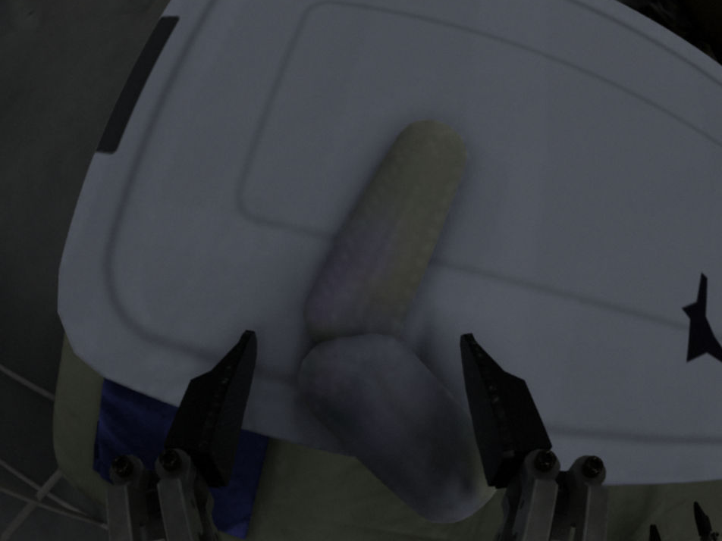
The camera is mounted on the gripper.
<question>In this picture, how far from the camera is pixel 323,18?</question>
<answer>about 0.198 m</answer>
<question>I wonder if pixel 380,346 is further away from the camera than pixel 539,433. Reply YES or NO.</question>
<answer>YES</answer>
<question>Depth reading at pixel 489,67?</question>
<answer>about 0.196 m</answer>
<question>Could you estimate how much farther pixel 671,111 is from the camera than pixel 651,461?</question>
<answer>about 0.027 m</answer>
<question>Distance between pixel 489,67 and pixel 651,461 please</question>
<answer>about 0.255 m</answer>
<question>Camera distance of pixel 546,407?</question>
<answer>about 0.174 m</answer>
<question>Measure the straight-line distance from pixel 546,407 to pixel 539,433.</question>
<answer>about 0.099 m</answer>
